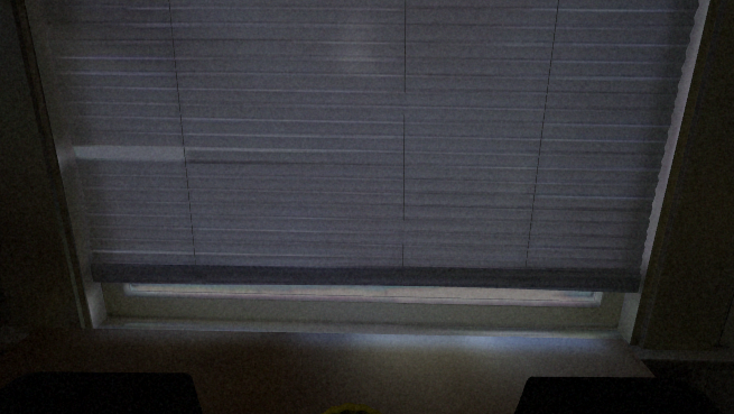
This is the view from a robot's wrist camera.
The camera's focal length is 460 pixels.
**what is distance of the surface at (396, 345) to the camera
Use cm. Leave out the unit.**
67.4

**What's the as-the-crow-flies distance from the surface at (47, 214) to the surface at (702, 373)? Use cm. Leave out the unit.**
107.7

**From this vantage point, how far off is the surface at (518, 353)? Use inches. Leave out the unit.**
25.8

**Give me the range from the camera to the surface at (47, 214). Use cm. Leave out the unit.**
68.5

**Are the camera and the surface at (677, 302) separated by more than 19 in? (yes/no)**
Yes.

